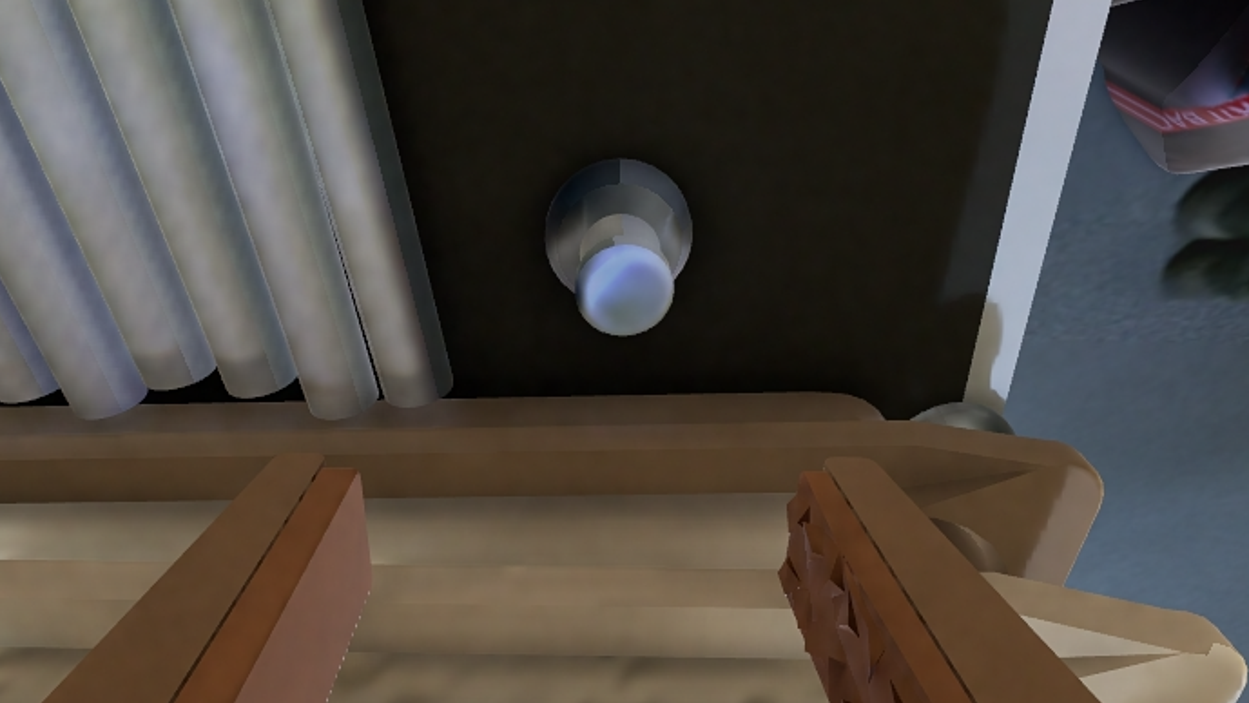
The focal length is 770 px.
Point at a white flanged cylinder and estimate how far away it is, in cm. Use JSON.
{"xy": [608, 260], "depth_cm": 14.7}
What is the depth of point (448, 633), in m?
0.117
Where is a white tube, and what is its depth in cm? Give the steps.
Position in the image: (345, 149)
Endpoints: (325, 202), (403, 179)
Size in pixels = √((403 - 325)² + (202 - 179)²) = 81 px
Actual size ≈ 1.7 cm
Distance = focal length · actual size / size in pixels = 770 · 1.7 / 81 = 16.2 cm
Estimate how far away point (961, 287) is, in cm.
18.5
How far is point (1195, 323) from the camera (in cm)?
100.5
